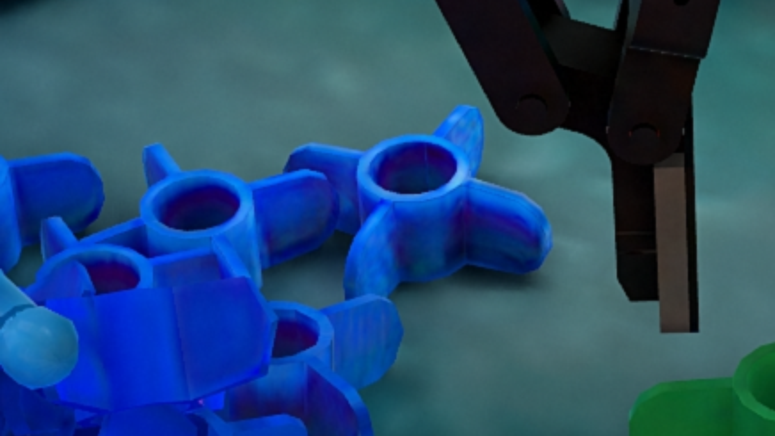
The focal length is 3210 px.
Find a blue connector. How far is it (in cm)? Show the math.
Location: (397, 194)
Endpoints: (401, 137), (436, 278)
Size in pixels = sqrt((436 - 401)^2 + (278 - 137)^2) = 145 px
True size: about 2.8 cm
Distance from the camera = focal length * true size / size in pixels = 3210 * 2.8 / 145 = 62.0 cm
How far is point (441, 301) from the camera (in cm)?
61.5
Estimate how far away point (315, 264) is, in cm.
62.5
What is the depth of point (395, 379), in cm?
59.7
